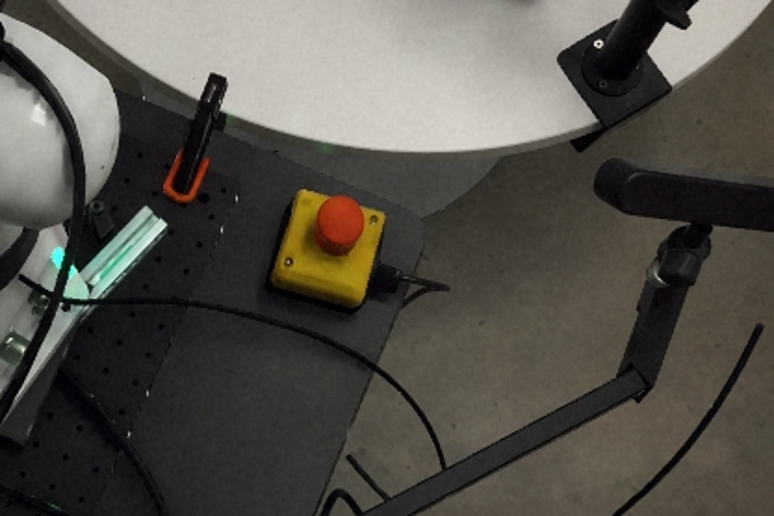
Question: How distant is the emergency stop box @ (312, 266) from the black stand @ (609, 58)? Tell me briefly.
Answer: Looks like 0.4 m.

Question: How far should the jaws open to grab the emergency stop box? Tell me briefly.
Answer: 0.1 m wide.

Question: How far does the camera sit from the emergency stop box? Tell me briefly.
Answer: About 1.1 m.

